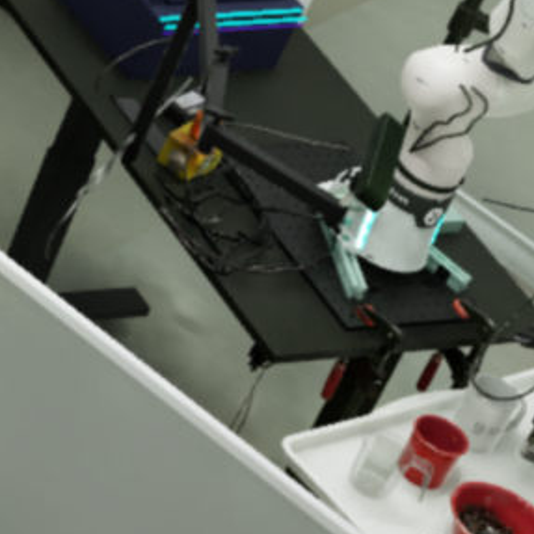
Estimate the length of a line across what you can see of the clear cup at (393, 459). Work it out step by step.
Actual size ~ 9.5 cm
Edge pixels: (386, 496), (399, 435)
Size in the image = sqrt((399 - 386)**2 + (496 - 435)**2) = 62 px
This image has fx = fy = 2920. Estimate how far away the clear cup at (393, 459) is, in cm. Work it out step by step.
Distance from the camera = focal length * actual size / size in the image = 2920 * 9.5 / 62 = 447.4 cm
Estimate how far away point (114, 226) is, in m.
6.064
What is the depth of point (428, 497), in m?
4.426
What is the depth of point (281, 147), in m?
4.923
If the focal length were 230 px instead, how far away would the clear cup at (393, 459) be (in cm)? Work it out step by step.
Distance from the camera = focal length * actual size / size in the image = 230 * 9.5 / 62 = 35.2 cm
